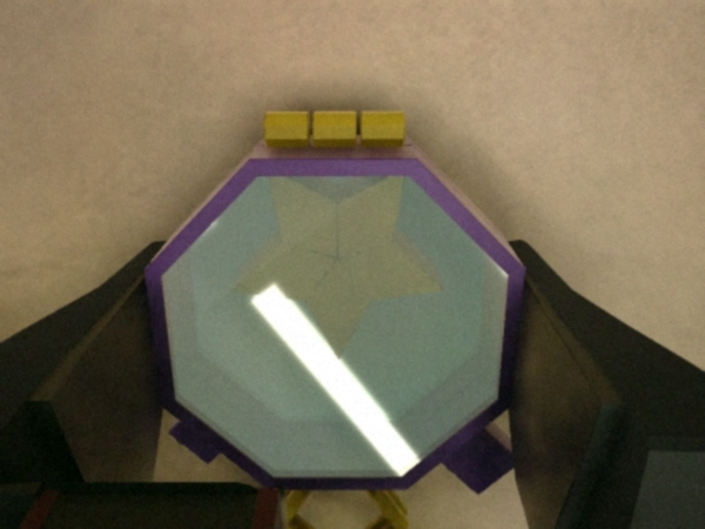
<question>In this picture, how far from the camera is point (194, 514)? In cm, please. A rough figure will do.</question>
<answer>8 centimeters</answer>
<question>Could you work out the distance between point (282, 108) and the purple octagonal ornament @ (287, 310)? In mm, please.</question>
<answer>48 millimeters</answer>
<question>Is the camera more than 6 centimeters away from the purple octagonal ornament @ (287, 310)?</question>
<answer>yes</answer>
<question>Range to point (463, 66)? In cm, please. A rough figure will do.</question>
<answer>15 centimeters</answer>
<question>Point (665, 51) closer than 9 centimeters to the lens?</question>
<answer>no</answer>
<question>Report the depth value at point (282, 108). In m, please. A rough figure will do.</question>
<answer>0.16 meters</answer>
